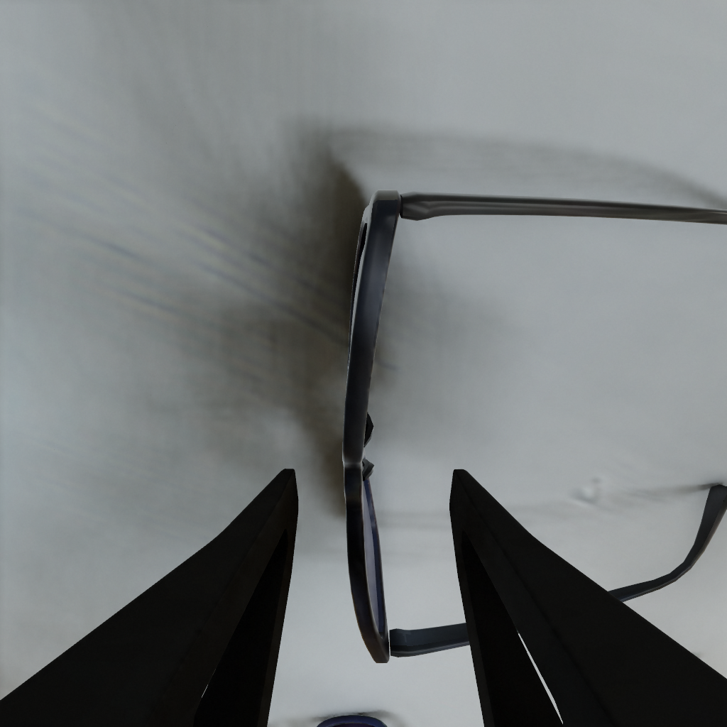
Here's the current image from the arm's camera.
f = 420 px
> In a straight line, how far is the spot at pixel (430,227) from the fingertips?
Around 77 mm, I'd say.
> What lateral and vertical jog brings the TCP onto the line toward the spot at pixel (653,96)?
Translate 72 mm to the right and 91 mm up.
> Please say whether the spot at pixel (122,216) lies to the right of the robot's hand. Reply YES or NO.
NO
> Is the spot at pixel (122,216) beyond where the jaws end up after a 80 mm advance along their pointing direction? Reply YES or NO.
NO
> How far must you still advance to be level with the spot at pixel (653,96)?
48 mm along the approach axis.
